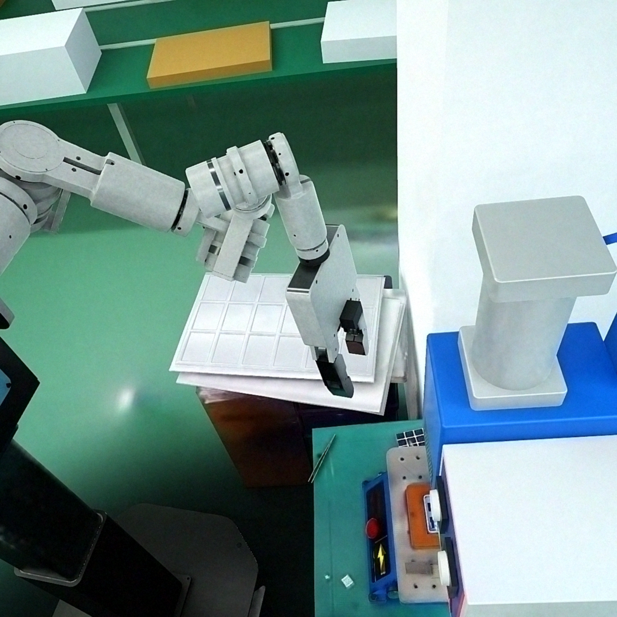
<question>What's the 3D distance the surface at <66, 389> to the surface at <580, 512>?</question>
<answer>2.16m.</answer>
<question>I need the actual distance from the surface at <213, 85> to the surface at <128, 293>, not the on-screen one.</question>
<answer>1.01m.</answer>
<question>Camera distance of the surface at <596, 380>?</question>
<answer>0.62m.</answer>
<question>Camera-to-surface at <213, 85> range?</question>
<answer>2.20m.</answer>
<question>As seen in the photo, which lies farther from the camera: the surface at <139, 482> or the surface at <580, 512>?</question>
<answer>The surface at <139, 482>.</answer>
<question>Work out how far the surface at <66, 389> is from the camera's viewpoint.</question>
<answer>2.33m.</answer>
